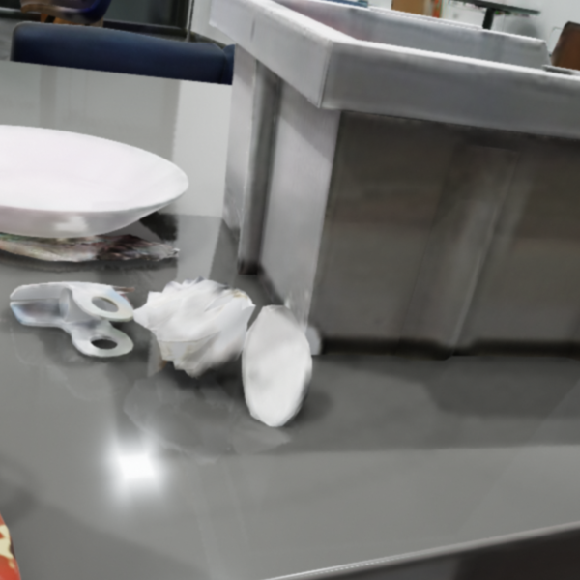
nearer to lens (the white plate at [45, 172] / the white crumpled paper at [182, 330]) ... white crumpled paper
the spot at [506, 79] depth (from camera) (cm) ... 35.5
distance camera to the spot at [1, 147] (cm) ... 60.2
